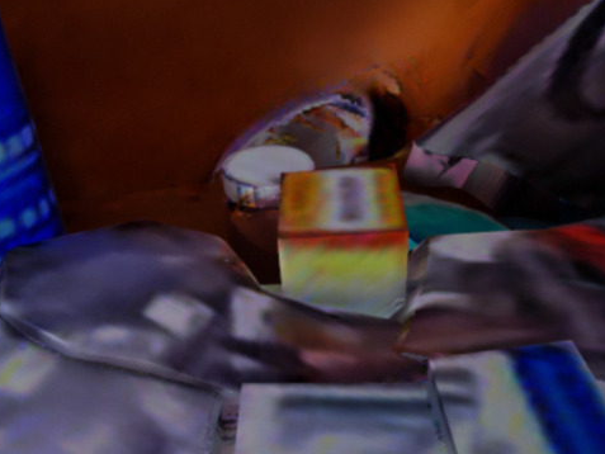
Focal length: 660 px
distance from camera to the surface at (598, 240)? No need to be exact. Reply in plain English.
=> The range from the camera to the surface at (598, 240) is 26 cm.
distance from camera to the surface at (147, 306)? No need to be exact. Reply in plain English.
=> The range from the camera to the surface at (147, 306) is 21 cm.
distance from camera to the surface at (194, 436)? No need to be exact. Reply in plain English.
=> The range from the camera to the surface at (194, 436) is 19 cm.
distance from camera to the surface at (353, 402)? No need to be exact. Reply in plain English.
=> The range from the camera to the surface at (353, 402) is 19 cm.
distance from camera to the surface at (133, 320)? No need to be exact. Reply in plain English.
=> The range from the camera to the surface at (133, 320) is 20 cm.
